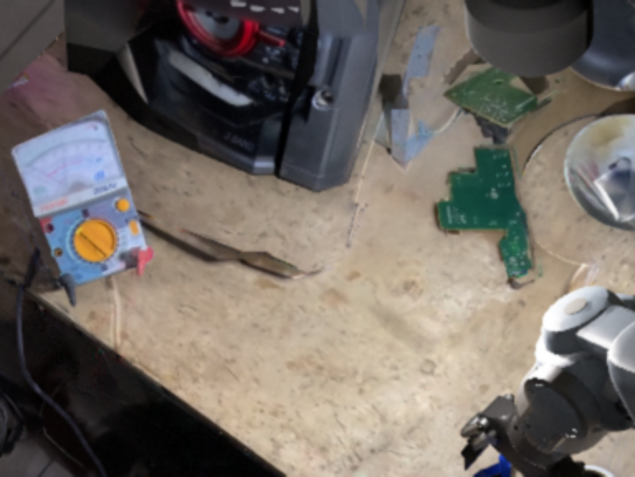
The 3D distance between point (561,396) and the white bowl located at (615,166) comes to 0.49 m.
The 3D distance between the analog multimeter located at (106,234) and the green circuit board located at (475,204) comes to 0.33 m.
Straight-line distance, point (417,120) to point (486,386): 0.28 m.
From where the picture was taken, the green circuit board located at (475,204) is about 1.99 m away.
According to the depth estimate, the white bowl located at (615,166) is 2.01 m from the camera.
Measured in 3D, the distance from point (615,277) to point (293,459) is 0.33 m.
